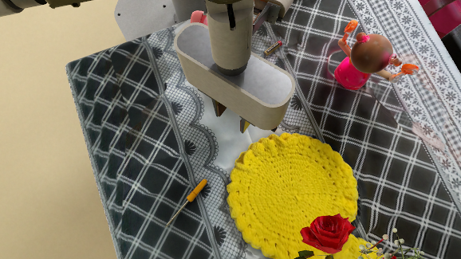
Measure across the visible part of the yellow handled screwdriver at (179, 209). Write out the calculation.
True size: about 14.0 cm
Edge pixels: (165, 227), (206, 179)
Apparent size = sqrt((206 - 165)^2 + (227 - 179)^2) = 63 px
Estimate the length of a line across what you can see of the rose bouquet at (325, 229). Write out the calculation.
True size: about 6.9 cm
Edge pixels: (311, 222), (347, 240)
Apparent size = sqrt((347 - 311)^2 + (240 - 222)^2) = 40 px
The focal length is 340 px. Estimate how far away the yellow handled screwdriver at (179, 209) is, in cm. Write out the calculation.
Depth = focal length * true size / apparent size = 340 * 14.0 / 63 = 75.6 cm
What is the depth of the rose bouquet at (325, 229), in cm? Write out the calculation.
Depth = focal length * true size / apparent size = 340 * 6.9 / 40 = 58.6 cm
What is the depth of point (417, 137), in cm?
76.6
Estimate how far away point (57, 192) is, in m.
1.575
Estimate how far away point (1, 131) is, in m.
1.662
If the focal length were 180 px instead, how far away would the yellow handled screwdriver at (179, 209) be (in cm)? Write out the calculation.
Depth = focal length * true size / apparent size = 180 * 14.0 / 63 = 40.0 cm
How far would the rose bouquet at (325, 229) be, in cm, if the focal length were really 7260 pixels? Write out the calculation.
Depth = focal length * true size / apparent size = 7260 * 6.9 / 40 = 1252.3 cm
